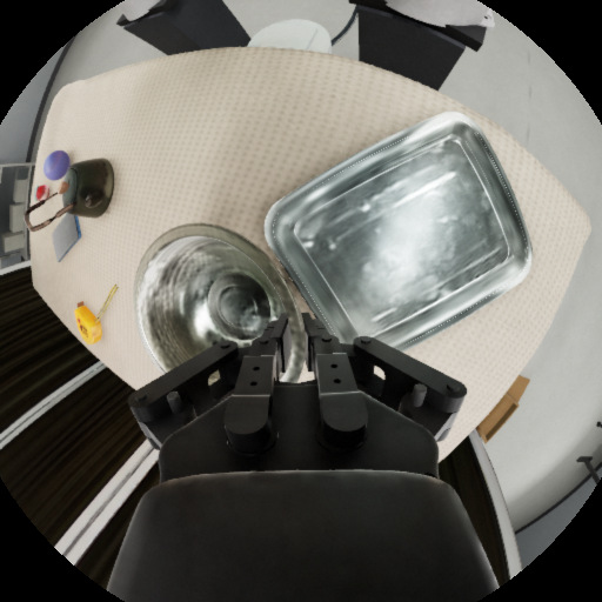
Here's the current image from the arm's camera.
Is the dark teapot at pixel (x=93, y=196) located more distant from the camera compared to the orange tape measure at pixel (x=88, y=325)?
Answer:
no
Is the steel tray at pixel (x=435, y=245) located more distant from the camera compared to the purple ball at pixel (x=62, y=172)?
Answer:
no
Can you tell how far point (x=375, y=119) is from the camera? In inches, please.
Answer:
approximately 7.3 inches
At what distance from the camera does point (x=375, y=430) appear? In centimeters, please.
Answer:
approximately 6.0 centimeters
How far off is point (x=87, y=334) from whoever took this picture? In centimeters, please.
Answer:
approximately 34.7 centimeters
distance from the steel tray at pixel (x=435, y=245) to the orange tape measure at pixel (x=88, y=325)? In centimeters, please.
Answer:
approximately 57.2 centimeters
